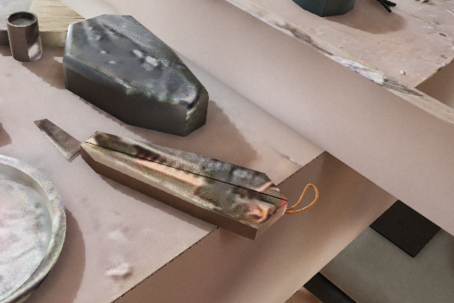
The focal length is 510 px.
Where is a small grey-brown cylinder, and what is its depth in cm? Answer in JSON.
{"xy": [26, 49], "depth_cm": 50.5}
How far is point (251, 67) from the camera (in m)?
0.474
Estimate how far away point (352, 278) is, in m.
1.062
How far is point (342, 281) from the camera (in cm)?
107.8
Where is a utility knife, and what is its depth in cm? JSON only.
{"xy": [233, 172], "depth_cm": 40.2}
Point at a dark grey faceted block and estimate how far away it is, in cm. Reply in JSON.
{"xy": [132, 93], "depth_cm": 43.3}
